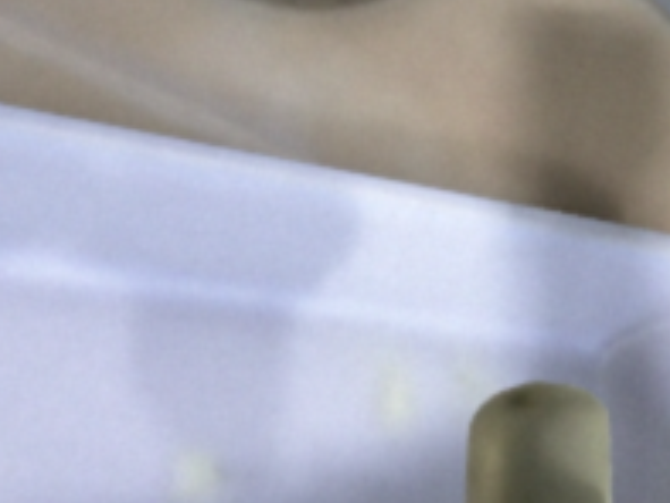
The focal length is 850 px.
[request] Need depth of pixel (484,212) from the camera. Answer in a sentence.
[reply] The distance between the camera and pixel (484,212) comes out to 0.194 m.
[request] Is the distance from the camera to pixel (266,212) greater than the distance to pixel (511,25)?
[reply] nope
[request] how far is it pixel (256,314) to pixel (266,212)
Answer in a sentence.
[reply] From pixel (256,314) to pixel (266,212) it is 0.025 m.
[request] Pixel (256,314) or pixel (226,76), farther from camera? Answer in a sentence.
[reply] Of the pair pixel (256,314) and pixel (226,76), the one farther out is pixel (226,76).
[request] If I'm looking through this camera, how far away is pixel (658,18)? Answer in a sentence.
[reply] The distance between the camera and pixel (658,18) comes out to 0.274 m.
[request] What's the camera's distance to pixel (171,501)? Answer in a sentence.
[reply] The distance between the camera and pixel (171,501) comes out to 0.185 m.
